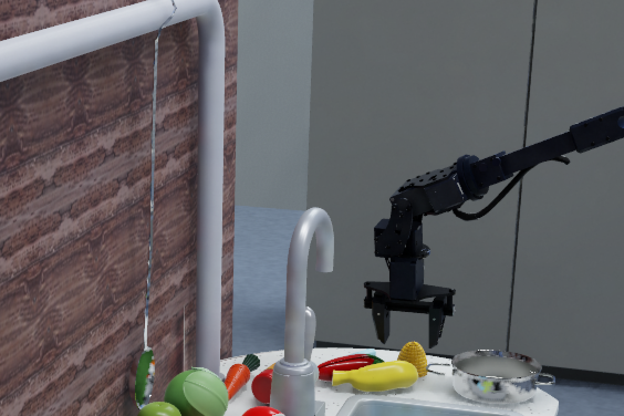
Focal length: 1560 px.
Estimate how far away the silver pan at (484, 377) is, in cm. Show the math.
Actual size ≈ 11.2 cm
Edges: (453, 376), (554, 376)
Size in pixels = 554 - 453 = 101 px
Distance = focal length · actual size / size in pixels = 1560 · 11.2 / 101 = 173.0 cm
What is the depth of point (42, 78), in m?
1.266
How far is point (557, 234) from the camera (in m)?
3.188
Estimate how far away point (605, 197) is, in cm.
313.4
